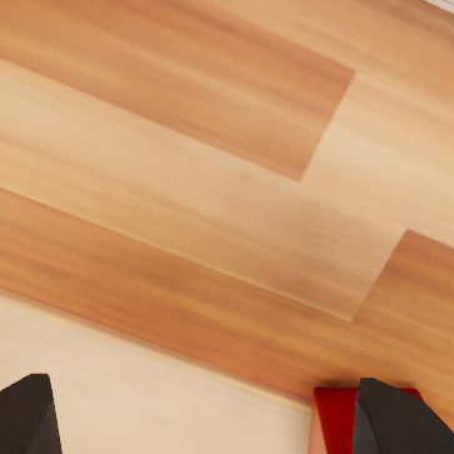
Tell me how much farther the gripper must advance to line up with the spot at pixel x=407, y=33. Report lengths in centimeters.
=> 4.5 centimeters
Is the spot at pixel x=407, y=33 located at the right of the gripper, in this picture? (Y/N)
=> Y
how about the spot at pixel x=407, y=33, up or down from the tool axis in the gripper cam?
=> up
